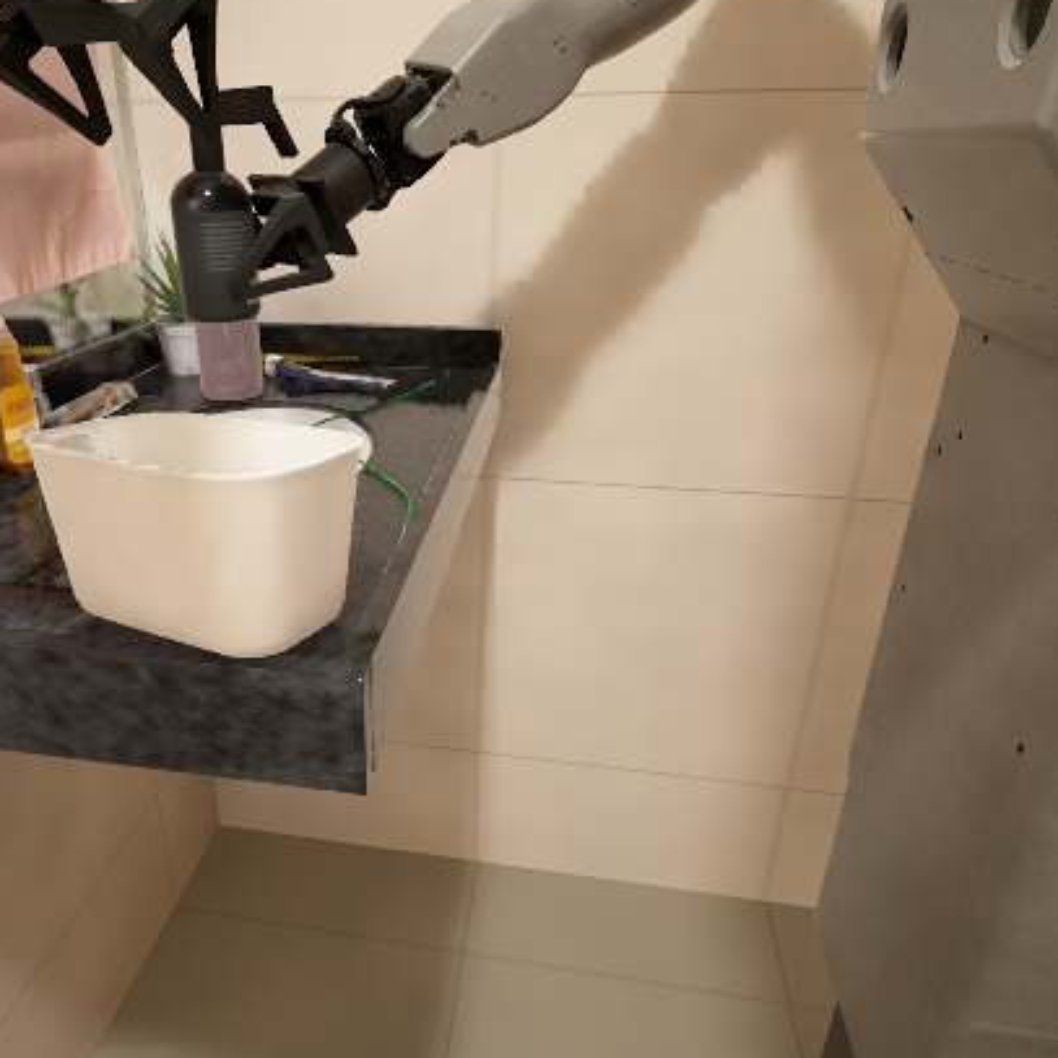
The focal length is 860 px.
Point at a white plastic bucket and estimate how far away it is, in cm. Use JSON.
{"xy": [165, 484], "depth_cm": 44.4}
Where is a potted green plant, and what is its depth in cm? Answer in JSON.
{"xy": [180, 331], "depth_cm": 111.3}
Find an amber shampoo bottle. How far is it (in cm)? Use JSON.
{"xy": [1, 373], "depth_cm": 75.0}
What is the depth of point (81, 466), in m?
0.470
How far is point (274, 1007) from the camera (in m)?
1.287
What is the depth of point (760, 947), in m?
1.377
